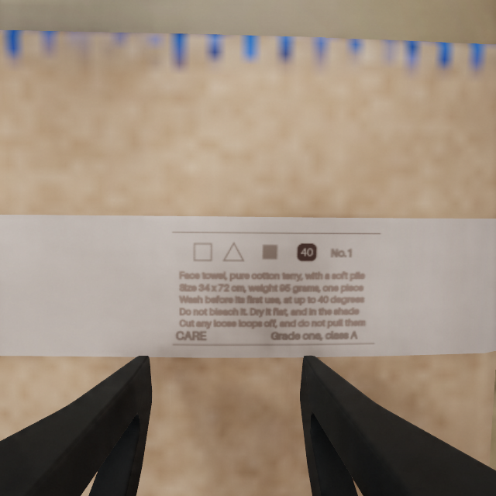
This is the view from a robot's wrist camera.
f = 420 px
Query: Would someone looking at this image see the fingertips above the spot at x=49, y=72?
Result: no
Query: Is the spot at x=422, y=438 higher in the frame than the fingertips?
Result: no
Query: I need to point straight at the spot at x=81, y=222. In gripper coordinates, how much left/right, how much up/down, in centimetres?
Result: left 4.0, then up 3.5
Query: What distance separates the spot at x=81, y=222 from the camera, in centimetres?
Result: 11.8
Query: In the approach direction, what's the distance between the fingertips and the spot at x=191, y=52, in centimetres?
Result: 3.5
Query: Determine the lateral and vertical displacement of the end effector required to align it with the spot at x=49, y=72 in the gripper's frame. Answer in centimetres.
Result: left 4.7, then up 7.4
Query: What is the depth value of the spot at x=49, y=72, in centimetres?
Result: 11.4
